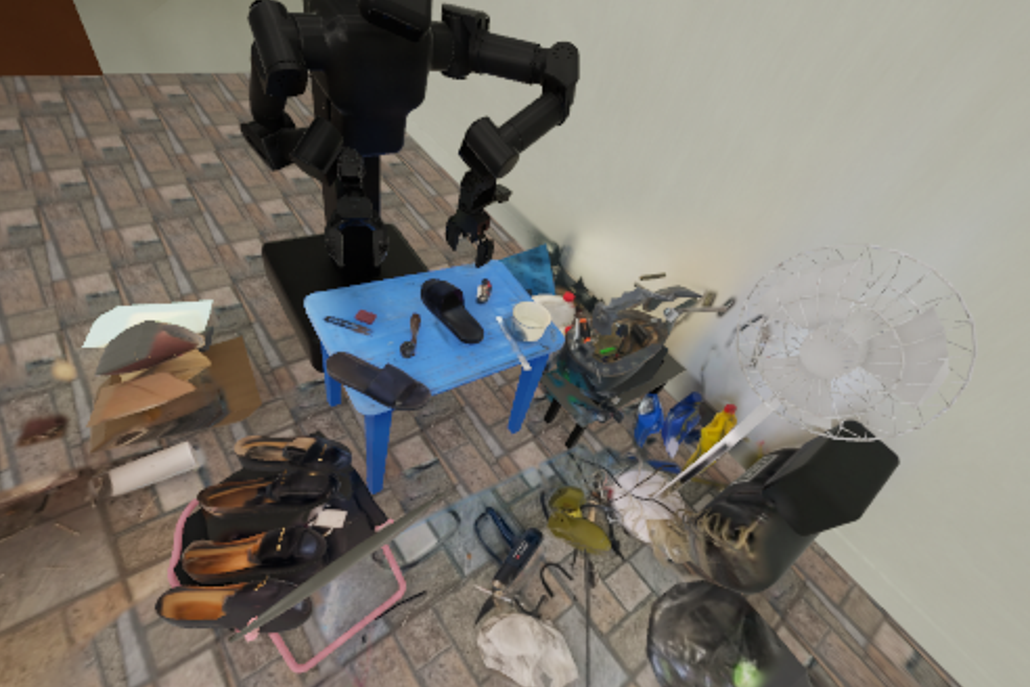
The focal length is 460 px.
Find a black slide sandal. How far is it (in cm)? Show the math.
Pixel: (390, 384)
Endpoints: (329, 356), (426, 404)
Size in pixels = sqrt((426 - 329)^2 + (404 - 356)^2) = 108 px
Real size: about 28.8 cm
Distance = focal length * real size / size in pixels = 460 * 28.8 / 108 = 122.7 cm
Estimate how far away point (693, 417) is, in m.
1.75
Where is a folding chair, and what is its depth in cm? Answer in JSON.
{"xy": [359, 537], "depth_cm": 115.7}
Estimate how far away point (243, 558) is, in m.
1.05
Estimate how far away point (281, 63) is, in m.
0.97
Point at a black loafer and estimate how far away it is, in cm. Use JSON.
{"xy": [298, 449], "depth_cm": 115.7}
